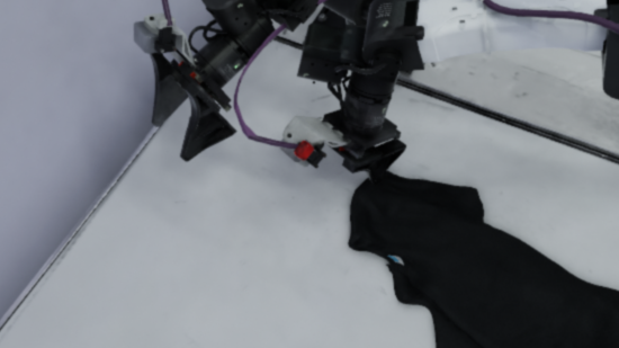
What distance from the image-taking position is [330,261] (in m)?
0.894

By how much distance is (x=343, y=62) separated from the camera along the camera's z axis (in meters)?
0.730

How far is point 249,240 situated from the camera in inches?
36.61

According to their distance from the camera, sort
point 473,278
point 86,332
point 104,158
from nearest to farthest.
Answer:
point 473,278, point 86,332, point 104,158

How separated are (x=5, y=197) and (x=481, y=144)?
71.7cm

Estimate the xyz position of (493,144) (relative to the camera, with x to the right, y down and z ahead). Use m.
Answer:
(0.275, -0.045, 0.935)

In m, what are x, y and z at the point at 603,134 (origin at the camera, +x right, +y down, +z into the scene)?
(0.421, -0.058, 0.904)

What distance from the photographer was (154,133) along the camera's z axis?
42.13 inches

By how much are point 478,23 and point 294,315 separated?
46.7 cm

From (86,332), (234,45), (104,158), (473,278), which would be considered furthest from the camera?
(104,158)

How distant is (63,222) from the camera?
102.1 cm

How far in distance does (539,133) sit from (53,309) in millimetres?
790

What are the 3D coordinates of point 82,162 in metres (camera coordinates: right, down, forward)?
(-0.380, -0.019, 1.003)

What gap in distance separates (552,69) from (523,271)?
336mm

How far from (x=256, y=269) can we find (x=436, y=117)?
36.6 cm

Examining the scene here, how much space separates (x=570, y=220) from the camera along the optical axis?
34.03 inches

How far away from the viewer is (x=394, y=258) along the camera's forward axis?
2.859ft

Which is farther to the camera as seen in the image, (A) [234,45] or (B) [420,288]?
(B) [420,288]

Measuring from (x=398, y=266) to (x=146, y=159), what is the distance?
0.460 meters

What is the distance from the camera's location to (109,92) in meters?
0.991

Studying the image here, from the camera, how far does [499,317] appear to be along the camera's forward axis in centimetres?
80.9

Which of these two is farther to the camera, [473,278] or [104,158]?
[104,158]
